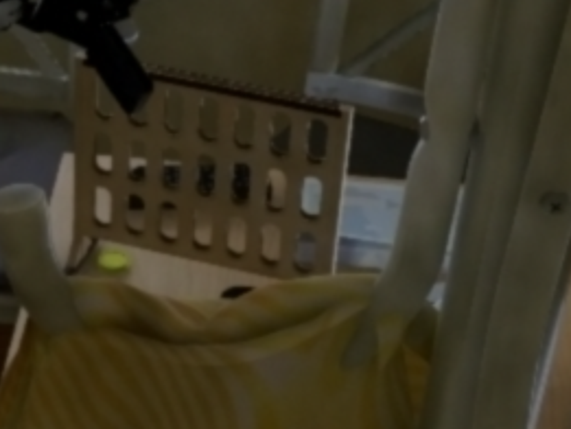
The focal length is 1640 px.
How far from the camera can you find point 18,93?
7.777 feet

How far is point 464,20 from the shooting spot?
0.468m

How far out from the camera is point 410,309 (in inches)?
20.49

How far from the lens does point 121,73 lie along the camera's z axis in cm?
72.0

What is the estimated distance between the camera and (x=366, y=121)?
2.443 metres

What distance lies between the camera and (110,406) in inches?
20.34

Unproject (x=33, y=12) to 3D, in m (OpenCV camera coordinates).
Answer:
(-0.113, -0.091, 0.734)

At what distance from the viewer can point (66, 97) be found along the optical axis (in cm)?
235.1

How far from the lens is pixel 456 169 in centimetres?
49.5

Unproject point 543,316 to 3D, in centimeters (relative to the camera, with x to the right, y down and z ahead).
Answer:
(7.6, 3.0, 48.9)

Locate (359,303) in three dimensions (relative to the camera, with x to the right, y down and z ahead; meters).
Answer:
(0.024, 0.028, 0.524)

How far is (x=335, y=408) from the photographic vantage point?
21.19 inches
